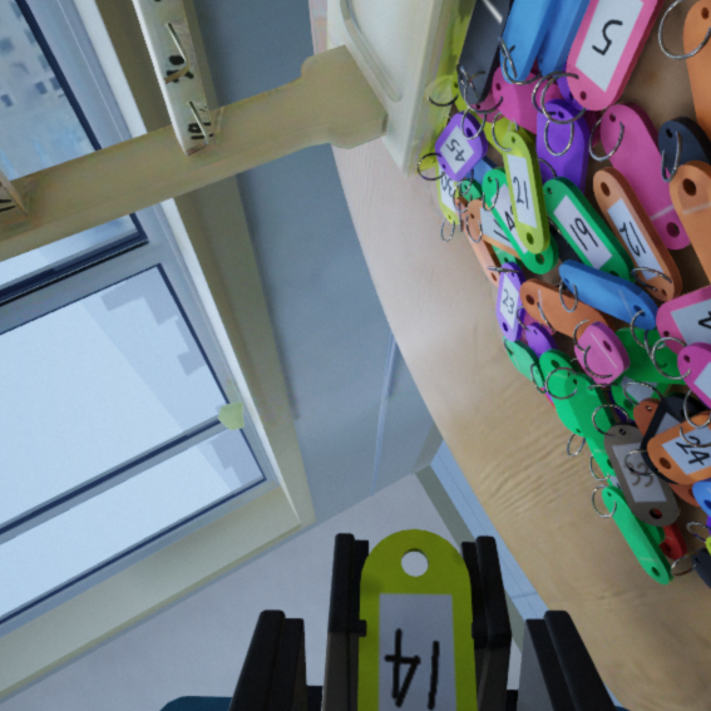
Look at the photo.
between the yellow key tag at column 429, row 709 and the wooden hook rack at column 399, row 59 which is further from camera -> wooden hook rack
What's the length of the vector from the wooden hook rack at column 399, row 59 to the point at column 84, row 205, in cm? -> 15.2
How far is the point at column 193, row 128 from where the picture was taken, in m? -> 0.291
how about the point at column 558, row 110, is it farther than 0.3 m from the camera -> no
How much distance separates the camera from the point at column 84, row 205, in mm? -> 295
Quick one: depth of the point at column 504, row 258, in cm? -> 31.4
